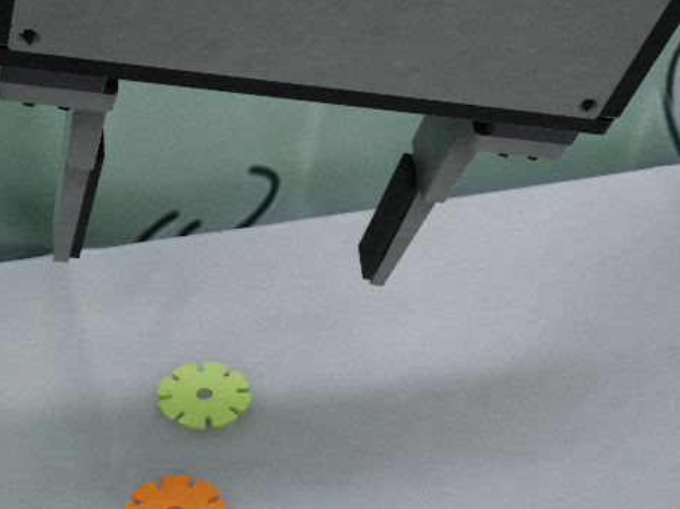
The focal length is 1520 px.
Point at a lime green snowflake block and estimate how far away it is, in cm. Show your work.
Position in the image: (185, 400)
Endpoints: (157, 395), (250, 395)
Size in pixels = 250 - 157 = 93 px
True size ≈ 3.2 cm
Distance = focal length * true size / size in pixels = 1520 * 3.2 / 93 = 52.3 cm
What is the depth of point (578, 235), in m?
0.620
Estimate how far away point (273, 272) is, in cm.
58.9
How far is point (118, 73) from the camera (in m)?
0.339
